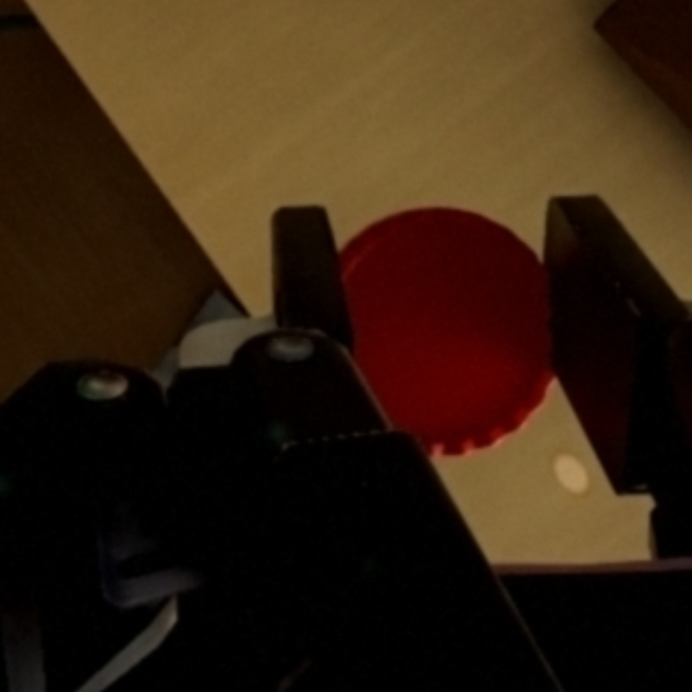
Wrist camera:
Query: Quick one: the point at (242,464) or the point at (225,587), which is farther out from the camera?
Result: the point at (225,587)
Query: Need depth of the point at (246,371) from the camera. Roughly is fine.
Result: 12 cm
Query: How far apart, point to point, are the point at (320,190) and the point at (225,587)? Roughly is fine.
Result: 78 cm
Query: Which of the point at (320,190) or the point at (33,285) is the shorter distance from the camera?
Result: the point at (320,190)
